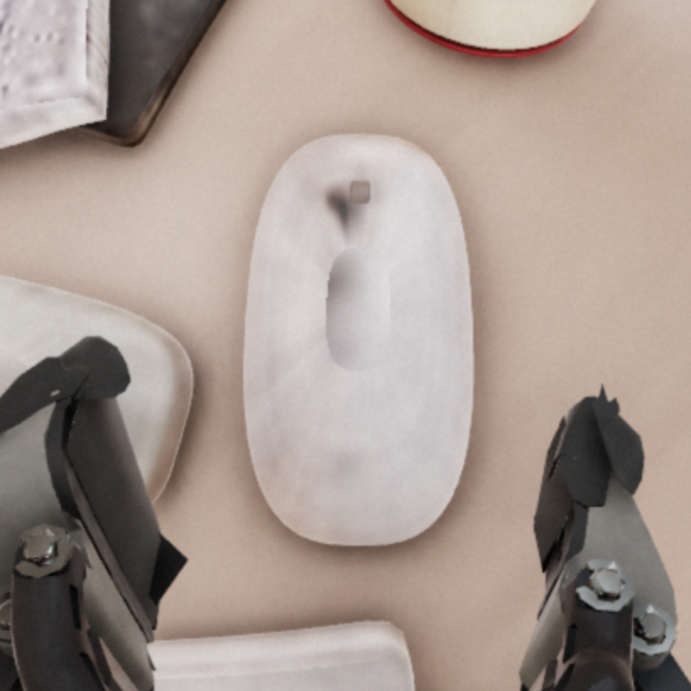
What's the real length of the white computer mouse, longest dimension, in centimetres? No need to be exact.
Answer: Around 13 cm.
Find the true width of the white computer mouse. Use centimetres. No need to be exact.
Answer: Around 6 cm.
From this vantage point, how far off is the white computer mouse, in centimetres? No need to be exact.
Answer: Around 16 cm.
